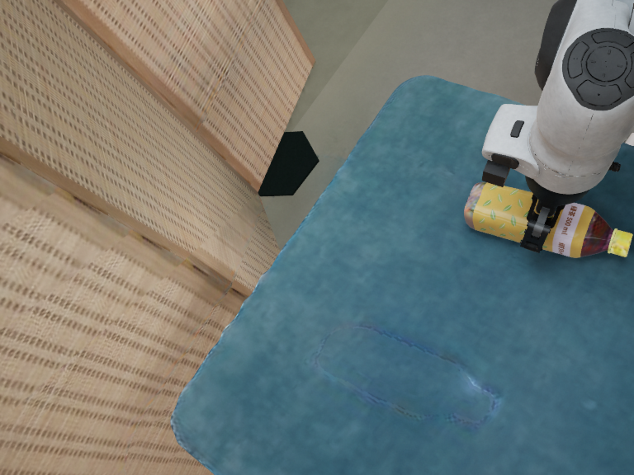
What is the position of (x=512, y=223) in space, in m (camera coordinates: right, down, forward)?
(0.258, -0.019, 0.834)

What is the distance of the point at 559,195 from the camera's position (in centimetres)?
70.0

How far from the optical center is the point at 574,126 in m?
0.560

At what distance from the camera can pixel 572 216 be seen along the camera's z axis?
80.9 cm

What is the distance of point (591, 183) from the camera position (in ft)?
2.162

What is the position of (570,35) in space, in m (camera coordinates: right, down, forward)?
(0.231, -0.185, 0.578)

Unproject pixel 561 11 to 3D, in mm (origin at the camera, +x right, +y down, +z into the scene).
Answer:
(234, -216, 603)

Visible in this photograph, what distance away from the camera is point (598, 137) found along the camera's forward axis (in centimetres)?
56.2

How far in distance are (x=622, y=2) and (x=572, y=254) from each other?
0.348m

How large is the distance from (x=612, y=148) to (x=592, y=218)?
23.4 centimetres

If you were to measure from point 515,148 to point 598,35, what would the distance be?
0.521ft

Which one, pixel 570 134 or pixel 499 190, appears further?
pixel 499 190

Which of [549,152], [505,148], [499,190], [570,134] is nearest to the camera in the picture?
[570,134]

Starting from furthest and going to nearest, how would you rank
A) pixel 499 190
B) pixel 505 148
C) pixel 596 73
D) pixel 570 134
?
1. pixel 499 190
2. pixel 505 148
3. pixel 570 134
4. pixel 596 73

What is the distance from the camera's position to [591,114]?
53.9 centimetres

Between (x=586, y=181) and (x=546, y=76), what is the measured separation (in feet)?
0.386

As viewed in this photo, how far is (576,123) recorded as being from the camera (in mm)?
554

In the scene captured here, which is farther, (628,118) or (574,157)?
(574,157)

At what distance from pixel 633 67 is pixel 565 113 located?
63 millimetres

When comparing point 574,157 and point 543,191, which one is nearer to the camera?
point 574,157

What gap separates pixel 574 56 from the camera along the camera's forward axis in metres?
0.538

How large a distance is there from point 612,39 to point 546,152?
13.1 cm

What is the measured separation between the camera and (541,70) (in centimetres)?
61.9
